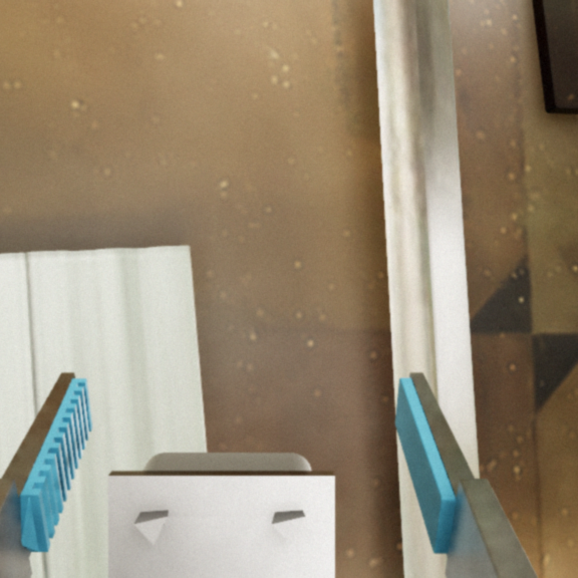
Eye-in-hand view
Q: how should the end effector move to reach the black try square, relative to itself
A: 190 mm to the right, 56 mm up and 268 mm forward
Q: how should the end effector move to reach the point at 453,130, relative to itself
A: 105 mm to the right, 32 mm up and 200 mm forward
Q: Looking at this frame, how far are the fingertips from the point at 137,349?
A: 119 mm
Q: How should I move, left or right, to get my gripper in line with the point at 45,264?
A: Left
Q: What is the projected distance from the fingertips to the point at 45,264 along the approach direction?
A: 113 mm
